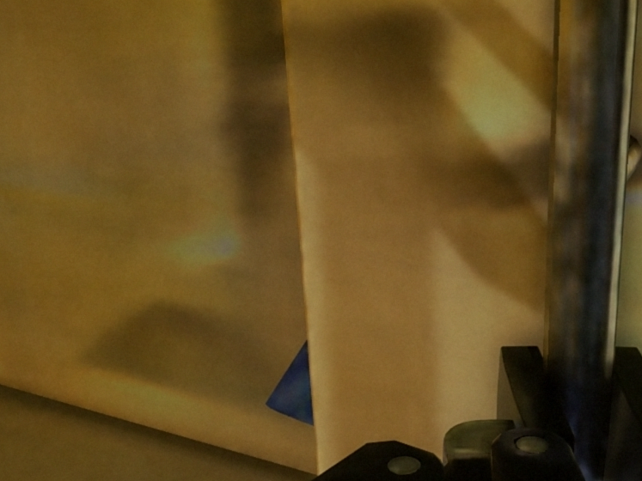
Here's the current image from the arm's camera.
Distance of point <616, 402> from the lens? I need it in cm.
I'd say 14.8 centimetres.
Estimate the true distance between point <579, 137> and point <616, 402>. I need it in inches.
It comes to 1.9 inches.
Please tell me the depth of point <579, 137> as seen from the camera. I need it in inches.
It's about 5.2 inches away.
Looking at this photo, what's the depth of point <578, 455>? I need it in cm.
The camera is 15.2 centimetres from point <578, 455>.
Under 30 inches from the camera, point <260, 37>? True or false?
True.
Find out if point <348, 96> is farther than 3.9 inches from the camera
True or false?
True.
